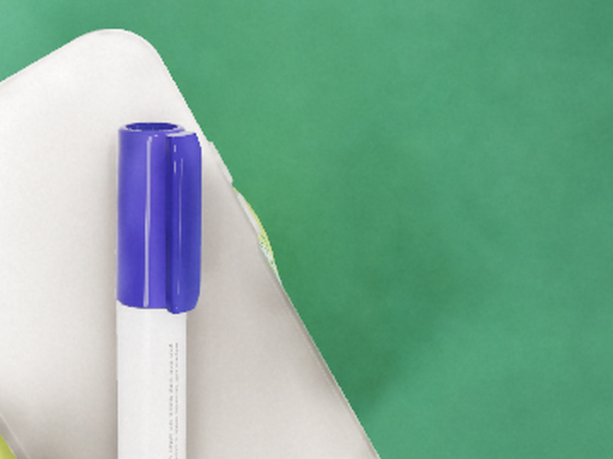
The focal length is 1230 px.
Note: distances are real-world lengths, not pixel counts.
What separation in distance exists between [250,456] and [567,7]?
0.169 metres

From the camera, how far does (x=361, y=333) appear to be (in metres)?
0.387

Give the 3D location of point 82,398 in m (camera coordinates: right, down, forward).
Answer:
(-0.050, 0.038, 0.271)

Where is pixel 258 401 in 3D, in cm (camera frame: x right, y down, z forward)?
(-1.1, 3.9, 27.7)

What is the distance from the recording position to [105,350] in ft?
0.883

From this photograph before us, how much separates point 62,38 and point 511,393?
0.584ft

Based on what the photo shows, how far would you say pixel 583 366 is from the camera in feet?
1.307

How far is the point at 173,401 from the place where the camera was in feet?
0.853

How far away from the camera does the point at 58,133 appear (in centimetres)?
25.6

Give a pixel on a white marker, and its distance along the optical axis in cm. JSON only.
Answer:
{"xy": [159, 458], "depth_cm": 26.1}

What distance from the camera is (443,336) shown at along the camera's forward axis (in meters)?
0.392

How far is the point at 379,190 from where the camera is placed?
1.230 ft

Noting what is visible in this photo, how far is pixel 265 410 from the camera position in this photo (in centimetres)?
27.8
